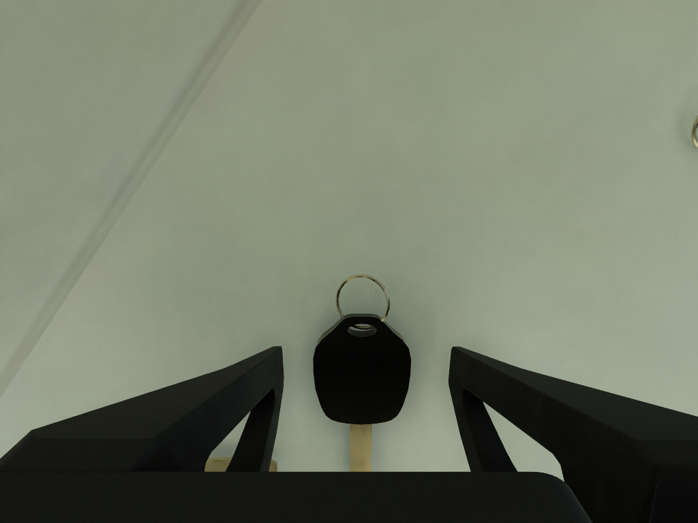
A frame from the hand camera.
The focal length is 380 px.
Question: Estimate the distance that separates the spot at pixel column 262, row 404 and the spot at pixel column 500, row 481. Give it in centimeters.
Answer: Approx. 8.1cm.

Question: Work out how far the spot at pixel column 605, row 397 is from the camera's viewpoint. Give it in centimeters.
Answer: Approx. 6.6cm.

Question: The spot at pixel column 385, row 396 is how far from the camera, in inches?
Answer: Approx. 5.1in.

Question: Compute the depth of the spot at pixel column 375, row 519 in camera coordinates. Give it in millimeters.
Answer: Approx. 40mm.

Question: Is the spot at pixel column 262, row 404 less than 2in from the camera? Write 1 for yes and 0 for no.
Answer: 0

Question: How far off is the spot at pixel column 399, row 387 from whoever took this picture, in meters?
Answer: Approx. 0.130m.

